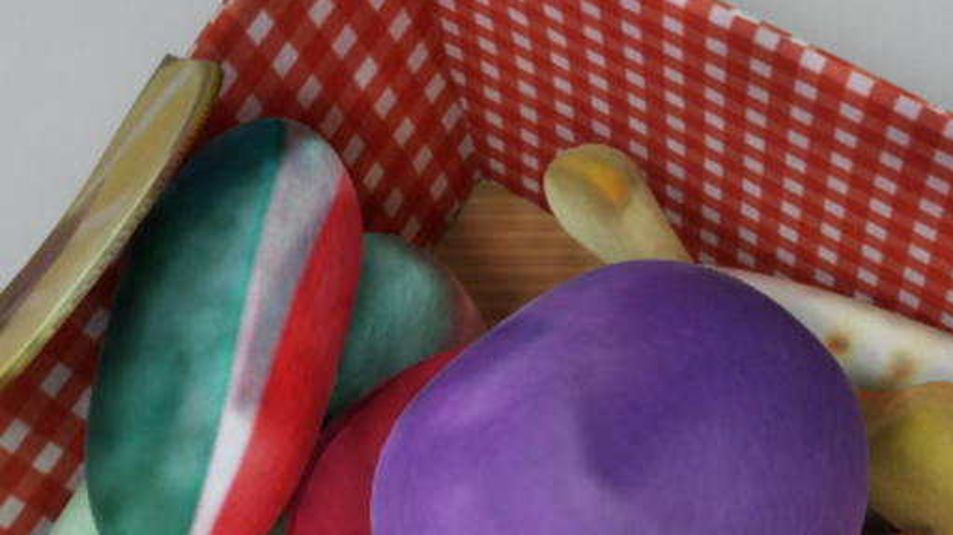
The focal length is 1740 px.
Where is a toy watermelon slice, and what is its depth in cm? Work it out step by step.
Position in the image: (271, 341)
Edges: (112, 306), (339, 362)
Apparent size = sqrt((339 - 112)**2 + (362 - 306)**2) = 234 px
Physical size ~ 3.6 cm
Distance = focal length * physical size / apparent size = 1740 * 3.6 / 234 = 26.8 cm
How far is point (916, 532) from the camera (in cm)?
28.5
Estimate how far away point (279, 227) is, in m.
0.270
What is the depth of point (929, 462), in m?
0.272
